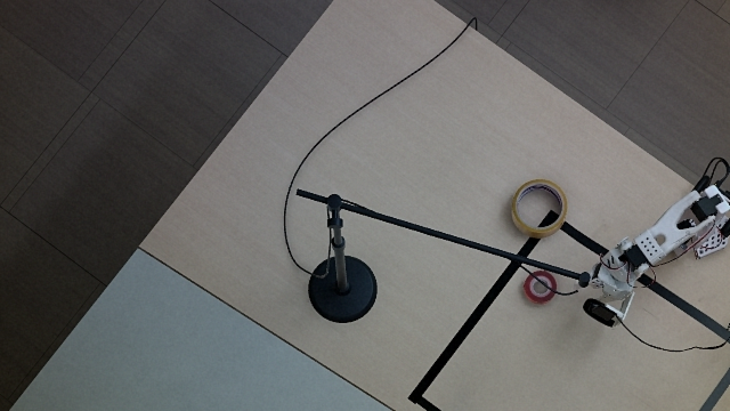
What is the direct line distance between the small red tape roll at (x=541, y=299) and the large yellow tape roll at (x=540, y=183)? about 0.7 ft
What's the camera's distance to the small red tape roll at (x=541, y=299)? about 15.5 ft
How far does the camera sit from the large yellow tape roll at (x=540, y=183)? about 15.6 ft
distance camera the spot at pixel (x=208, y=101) about 18.4 ft
